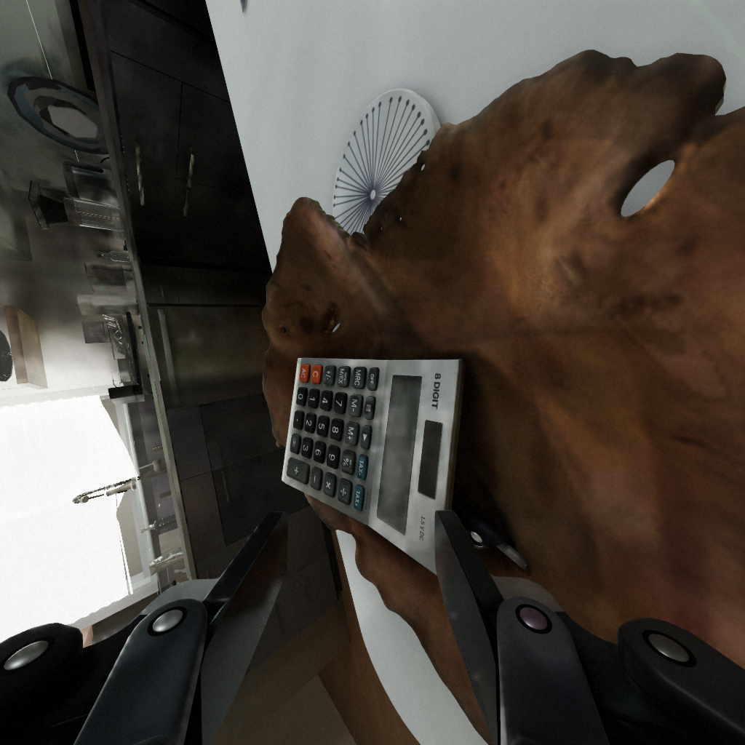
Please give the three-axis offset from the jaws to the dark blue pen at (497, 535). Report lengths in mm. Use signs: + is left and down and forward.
(-60, +17, +26)
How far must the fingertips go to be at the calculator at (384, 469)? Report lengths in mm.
58
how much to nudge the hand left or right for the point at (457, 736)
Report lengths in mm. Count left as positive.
-67
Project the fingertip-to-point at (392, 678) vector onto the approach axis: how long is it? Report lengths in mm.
159
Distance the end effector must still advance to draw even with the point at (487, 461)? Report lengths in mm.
39
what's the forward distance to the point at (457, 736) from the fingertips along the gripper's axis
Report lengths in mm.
99
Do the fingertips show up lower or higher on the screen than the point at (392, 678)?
higher
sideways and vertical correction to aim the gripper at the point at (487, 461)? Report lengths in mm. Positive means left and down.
(-61, -12)
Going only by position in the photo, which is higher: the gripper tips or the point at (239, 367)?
the point at (239, 367)
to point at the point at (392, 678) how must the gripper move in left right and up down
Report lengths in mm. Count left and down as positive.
(-23, +237)
